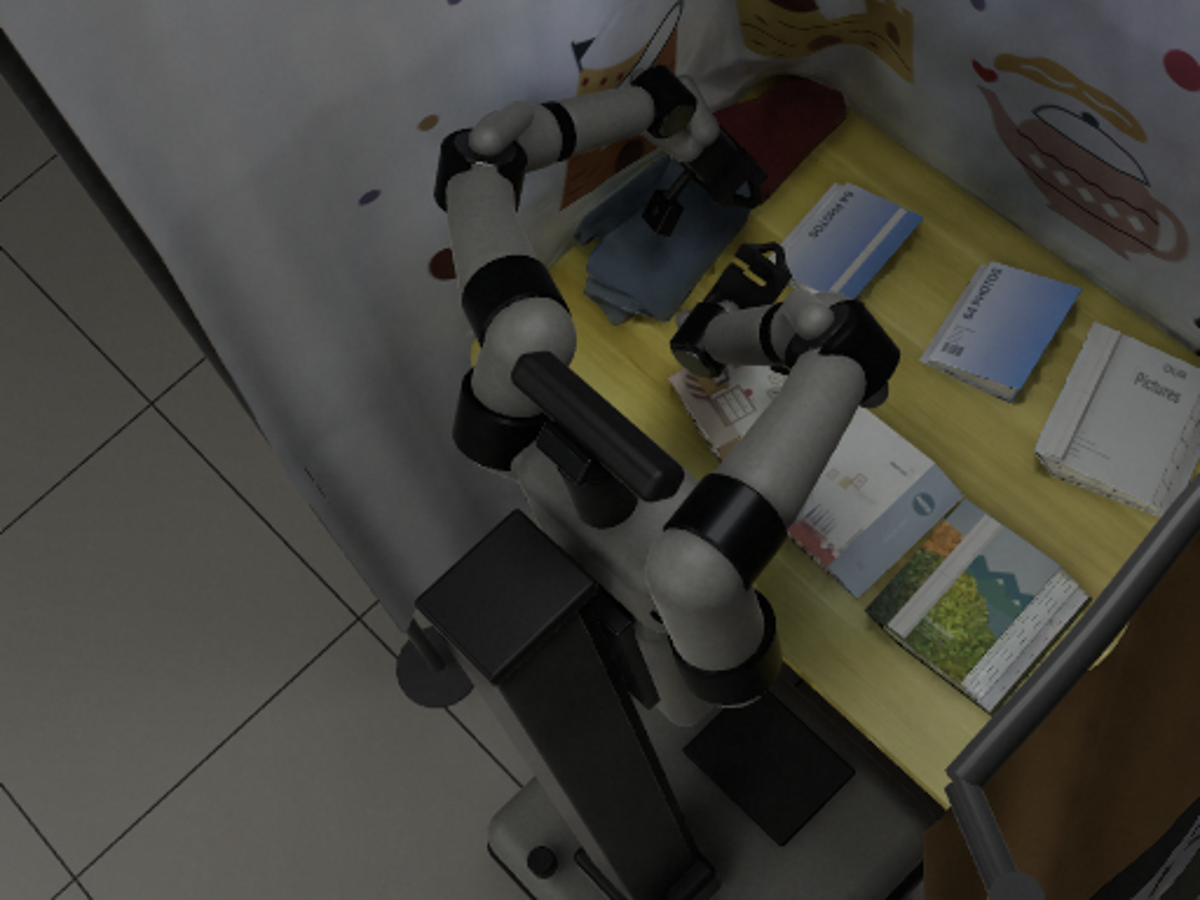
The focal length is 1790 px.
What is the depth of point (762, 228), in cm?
227.1
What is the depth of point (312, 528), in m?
3.029
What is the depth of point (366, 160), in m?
1.868
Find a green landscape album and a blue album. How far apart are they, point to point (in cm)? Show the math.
Green landscape album: at (999, 629), depth ≈ 195.5 cm
Blue album: at (1001, 357), depth ≈ 209.3 cm
Offset in the image plane ≈ 30.6 cm
Depth offset = 209.3 - 195.5 = 13.8 cm
Total distance = √(offset in the image plane² + depth offset²) = √(30.6² + 13.8²) = 33.6 cm
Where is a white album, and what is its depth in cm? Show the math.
Position in the image: (1114, 390)
Edges: (1098, 494), (1163, 351)
Size in the image = √((1163 - 1098)² + (494 - 351)²) = 157 px
True size ≈ 18.8 cm
Distance from the camera = focal length · true size / size in the image = 1790 · 18.8 / 157 = 214.3 cm
